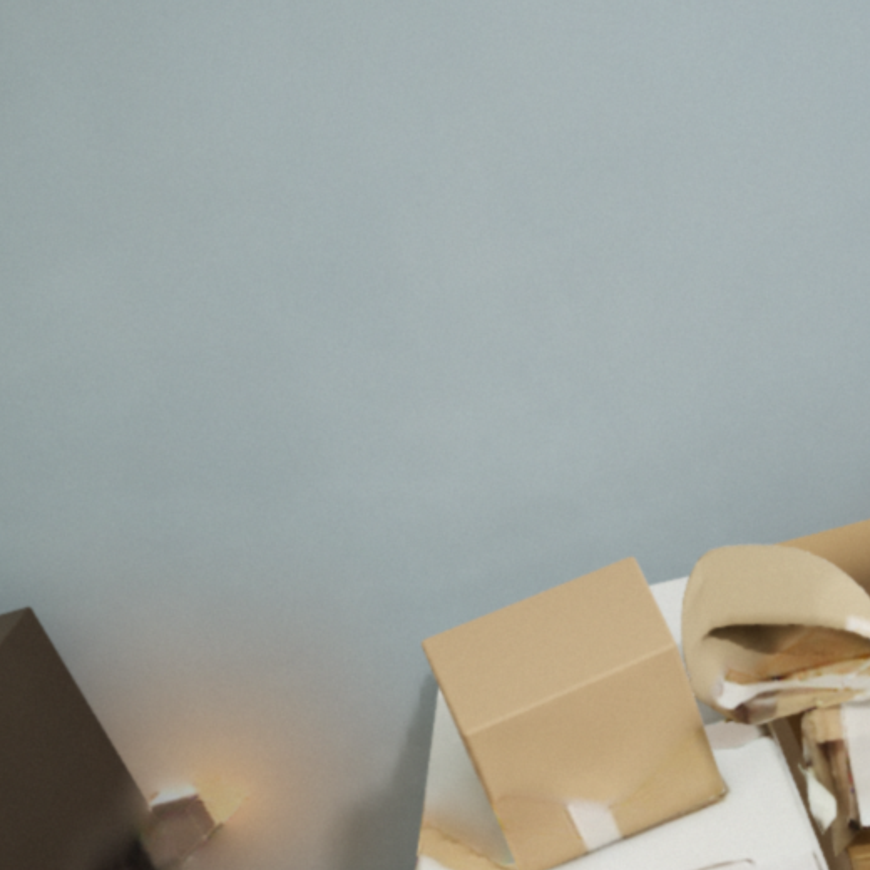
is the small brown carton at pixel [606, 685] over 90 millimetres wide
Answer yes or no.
yes
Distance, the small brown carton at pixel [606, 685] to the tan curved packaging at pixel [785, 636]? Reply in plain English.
The small brown carton at pixel [606, 685] and the tan curved packaging at pixel [785, 636] are 161 millimetres apart.
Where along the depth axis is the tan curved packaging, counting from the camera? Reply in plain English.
Measured from the camera, the tan curved packaging is 756 millimetres away.
